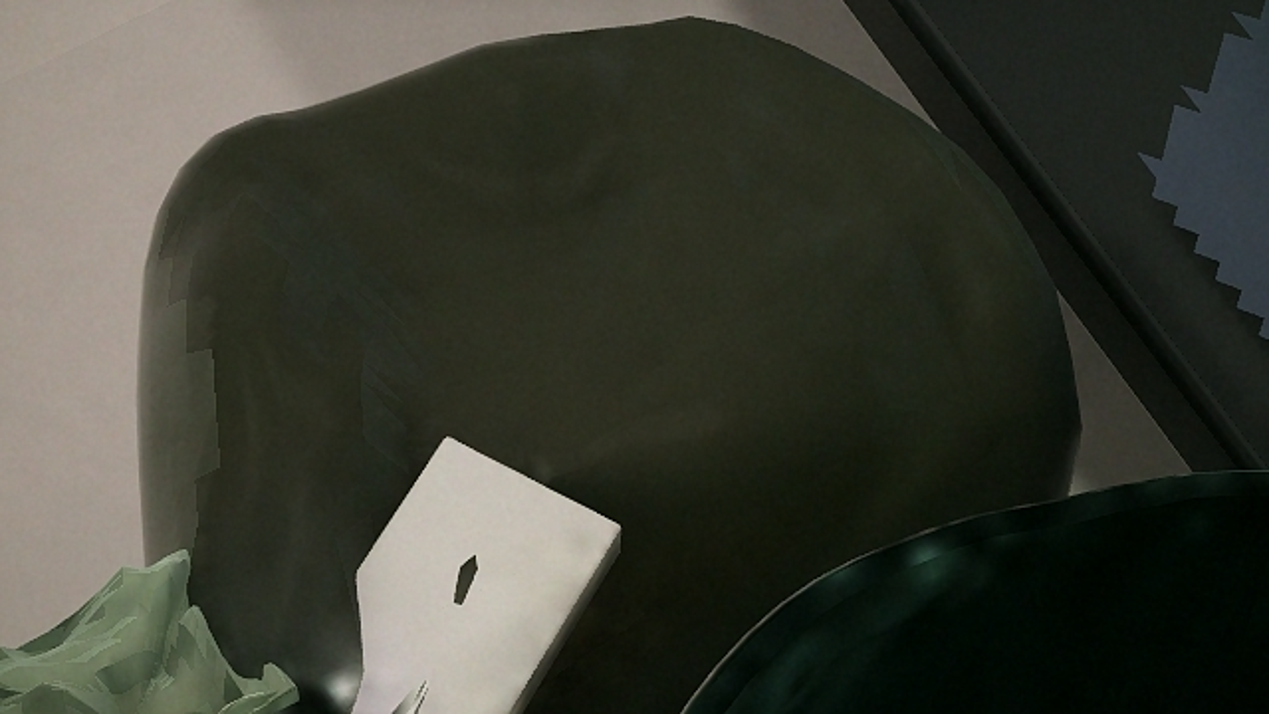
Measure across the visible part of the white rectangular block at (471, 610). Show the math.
Actual size ~ 4.0 cm
Edges: (370, 549), (553, 660)
Size in pixels = sqrt((553 - 370)**2 + (660 - 549)**2) = 214 px
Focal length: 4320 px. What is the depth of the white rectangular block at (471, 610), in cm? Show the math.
Distance from the camera = focal length * actual size / size in pixels = 4320 * 4.0 / 214 = 80.7 cm
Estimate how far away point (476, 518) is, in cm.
81.9
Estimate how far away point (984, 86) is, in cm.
96.8
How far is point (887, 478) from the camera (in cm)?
86.7
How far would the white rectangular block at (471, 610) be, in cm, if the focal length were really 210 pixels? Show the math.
Distance from the camera = focal length * actual size / size in pixels = 210 * 4.0 / 214 = 3.9 cm
